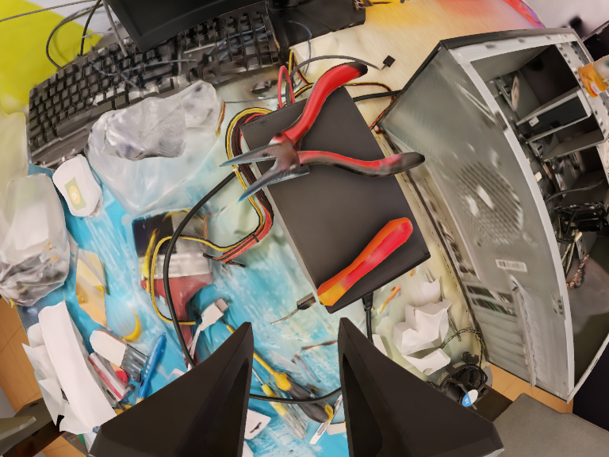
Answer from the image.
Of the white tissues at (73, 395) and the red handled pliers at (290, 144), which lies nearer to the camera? red handled pliers
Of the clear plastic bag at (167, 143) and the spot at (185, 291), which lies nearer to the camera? clear plastic bag at (167, 143)
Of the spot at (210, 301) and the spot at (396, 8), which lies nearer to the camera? spot at (210, 301)
